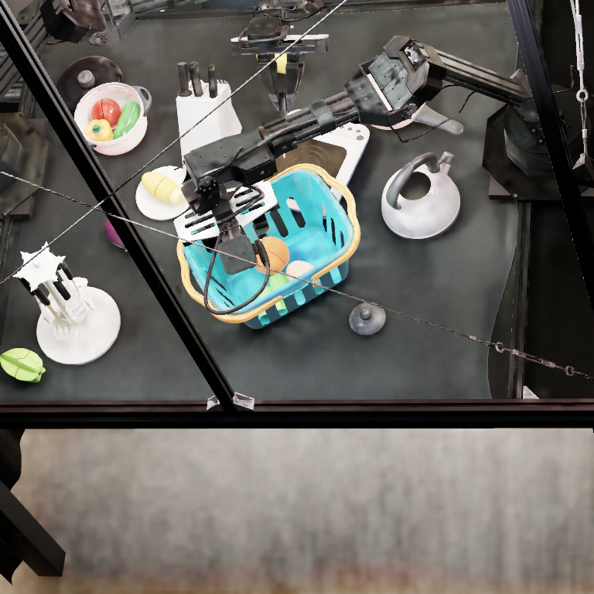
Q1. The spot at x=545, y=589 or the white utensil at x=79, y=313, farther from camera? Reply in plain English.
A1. Between the white utensil at x=79, y=313 and the spot at x=545, y=589, the one that lies farther from the camera is the spot at x=545, y=589.

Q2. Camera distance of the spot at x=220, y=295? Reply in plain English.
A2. The scene depth at the spot at x=220, y=295 is 10 feet.

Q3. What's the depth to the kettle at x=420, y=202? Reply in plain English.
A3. From where the picture was taken, the kettle at x=420, y=202 is about 10 feet away.

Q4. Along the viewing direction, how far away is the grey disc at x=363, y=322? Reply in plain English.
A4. The scene depth at the grey disc at x=363, y=322 is 10 feet.

